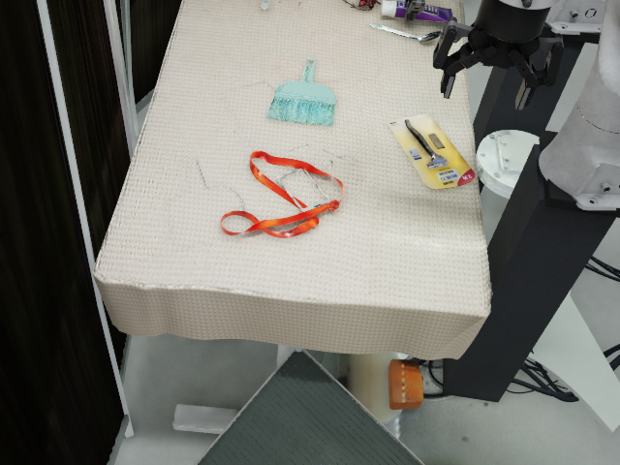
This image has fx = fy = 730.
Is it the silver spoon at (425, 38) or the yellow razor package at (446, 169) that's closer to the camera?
yellow razor package
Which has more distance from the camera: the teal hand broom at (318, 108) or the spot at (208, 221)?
teal hand broom at (318, 108)
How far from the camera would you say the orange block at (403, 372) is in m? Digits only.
1.80
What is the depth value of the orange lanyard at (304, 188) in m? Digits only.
1.22
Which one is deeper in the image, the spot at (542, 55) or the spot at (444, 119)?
spot at (542, 55)
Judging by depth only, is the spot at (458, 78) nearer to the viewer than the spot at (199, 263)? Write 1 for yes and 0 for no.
0
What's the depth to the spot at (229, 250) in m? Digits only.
1.14
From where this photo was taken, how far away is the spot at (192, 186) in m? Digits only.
1.21
